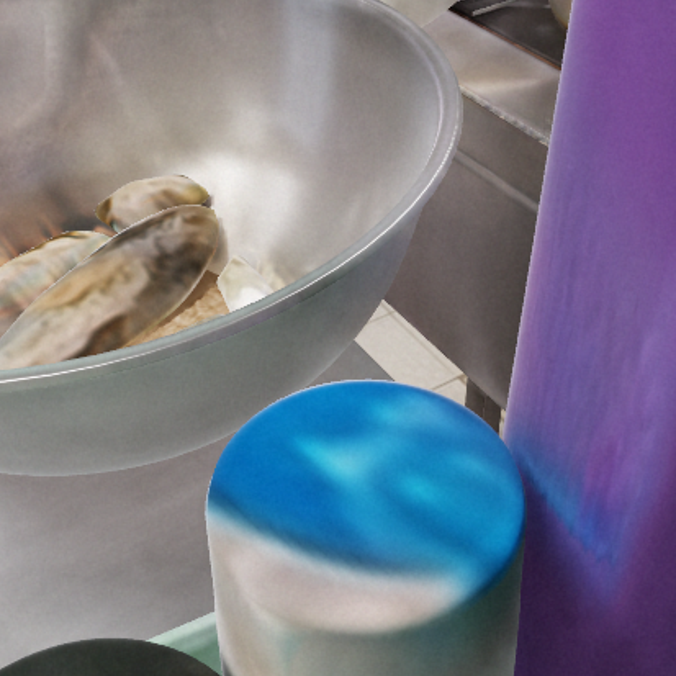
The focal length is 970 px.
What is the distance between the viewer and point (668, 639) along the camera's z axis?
0.17 m

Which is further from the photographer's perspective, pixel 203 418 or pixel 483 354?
pixel 483 354

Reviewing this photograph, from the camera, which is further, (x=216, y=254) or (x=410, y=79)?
(x=216, y=254)

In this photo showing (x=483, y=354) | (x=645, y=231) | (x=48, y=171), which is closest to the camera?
(x=645, y=231)

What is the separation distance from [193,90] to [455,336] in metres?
0.42

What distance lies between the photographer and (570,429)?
15.7cm

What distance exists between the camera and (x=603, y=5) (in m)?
0.12

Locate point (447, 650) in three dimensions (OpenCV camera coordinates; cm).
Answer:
(1.8, 5.0, 15.3)

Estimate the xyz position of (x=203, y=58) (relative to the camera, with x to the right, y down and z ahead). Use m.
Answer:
(-0.066, -0.137, 0.486)

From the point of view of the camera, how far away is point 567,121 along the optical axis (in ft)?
0.45

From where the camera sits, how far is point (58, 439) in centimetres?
29.6

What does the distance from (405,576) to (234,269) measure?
31.0 cm

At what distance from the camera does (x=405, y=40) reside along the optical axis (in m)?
0.40

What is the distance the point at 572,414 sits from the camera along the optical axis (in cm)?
15.5

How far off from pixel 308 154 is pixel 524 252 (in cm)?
29.6

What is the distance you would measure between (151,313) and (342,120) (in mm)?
125

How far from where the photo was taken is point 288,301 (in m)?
0.28

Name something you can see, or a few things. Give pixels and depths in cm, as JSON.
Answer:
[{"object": "blue-capped bottle", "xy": [414, 617], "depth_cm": 14.5}]
